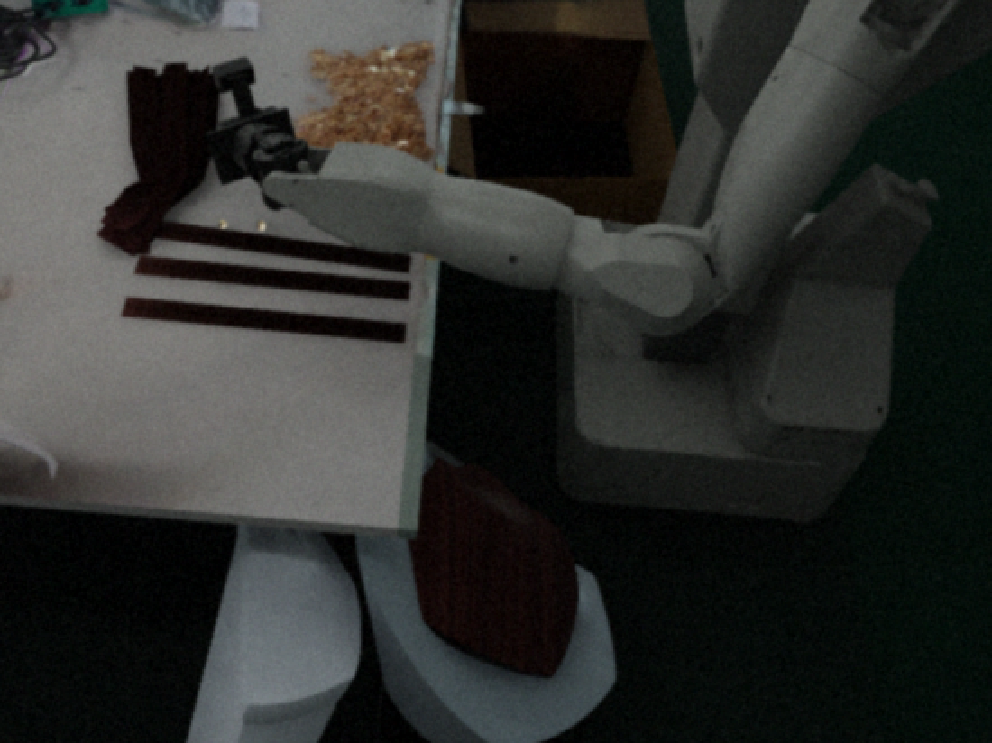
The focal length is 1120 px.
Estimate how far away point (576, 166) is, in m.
2.611
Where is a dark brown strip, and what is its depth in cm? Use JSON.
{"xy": [168, 307], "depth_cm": 131.0}
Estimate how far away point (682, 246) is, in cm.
120.0
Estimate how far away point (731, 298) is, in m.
1.799
